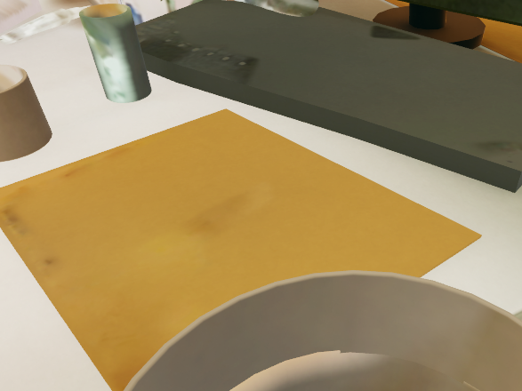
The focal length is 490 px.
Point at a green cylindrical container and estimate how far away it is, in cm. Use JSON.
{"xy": [128, 84], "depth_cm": 40.1}
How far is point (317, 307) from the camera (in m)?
0.07
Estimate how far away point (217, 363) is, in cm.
6.8
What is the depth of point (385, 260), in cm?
26.9
